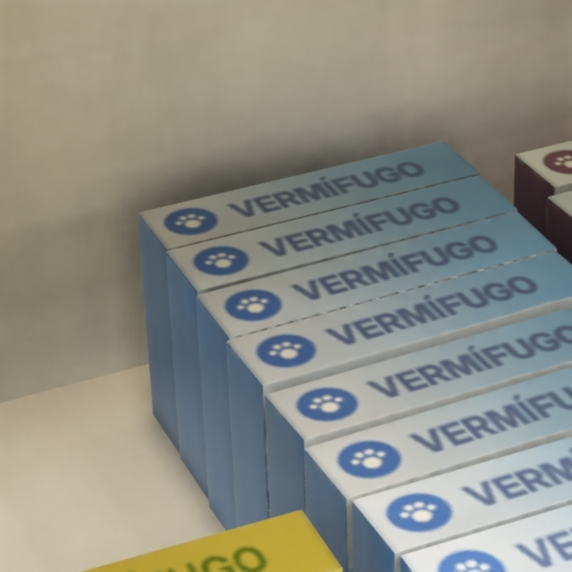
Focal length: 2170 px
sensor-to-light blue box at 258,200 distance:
57.4 cm
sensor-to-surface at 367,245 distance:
55.2 cm
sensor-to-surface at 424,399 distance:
49.2 cm
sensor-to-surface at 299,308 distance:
52.8 cm
